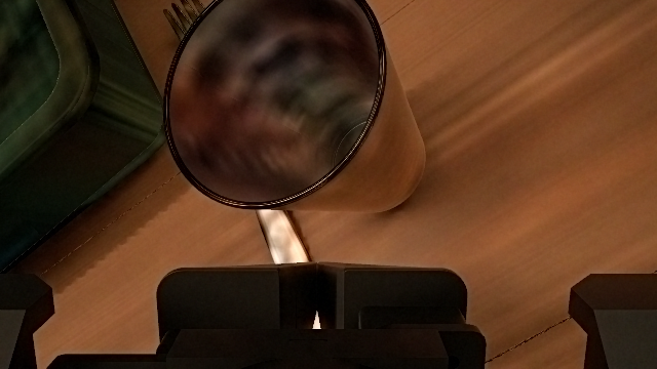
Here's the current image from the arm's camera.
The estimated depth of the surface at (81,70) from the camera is 23.1 cm.
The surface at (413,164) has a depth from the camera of 21.6 cm.
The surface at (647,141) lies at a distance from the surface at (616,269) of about 5.0 cm.
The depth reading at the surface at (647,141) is 21.3 cm.
